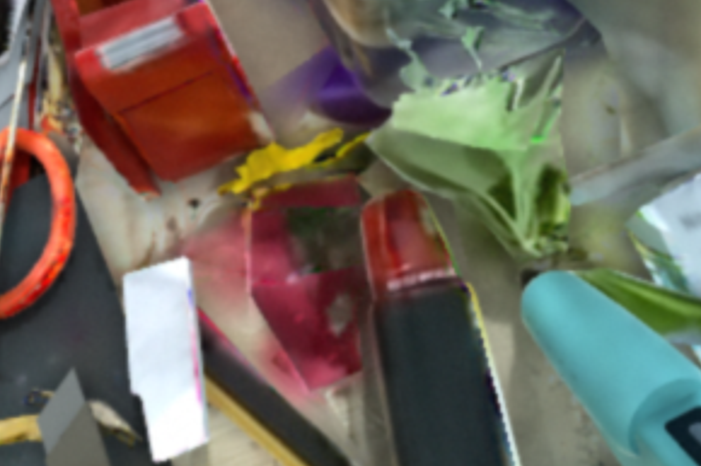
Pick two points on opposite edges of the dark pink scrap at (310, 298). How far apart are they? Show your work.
Real size: about 9.1 cm
Edge pixels: (301, 181), (317, 390)
Size in pixels = sqrt((317 - 301)^2 + (390 - 181)^2) = 210 px
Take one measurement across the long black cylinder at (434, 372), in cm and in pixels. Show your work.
Real size: about 3.9 cm
Edge pixels: (379, 387), (492, 358)
Size in pixels = sqrt((492 - 379)^2 + (387 - 358)^2) = 117 px
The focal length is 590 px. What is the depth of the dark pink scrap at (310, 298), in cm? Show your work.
Depth = focal length * real size / size in pixels = 590 * 9.1 / 210 = 25.6 cm
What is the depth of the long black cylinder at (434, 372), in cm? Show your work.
Depth = focal length * real size / size in pixels = 590 * 3.9 / 117 = 19.7 cm
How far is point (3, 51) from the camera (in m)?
0.289
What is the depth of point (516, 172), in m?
0.225
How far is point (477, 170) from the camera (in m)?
0.222
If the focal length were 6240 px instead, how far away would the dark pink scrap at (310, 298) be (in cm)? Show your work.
Depth = focal length * real size / size in pixels = 6240 * 9.1 / 210 = 270.4 cm
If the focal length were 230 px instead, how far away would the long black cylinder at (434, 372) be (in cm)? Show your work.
Depth = focal length * real size / size in pixels = 230 * 3.9 / 117 = 7.7 cm
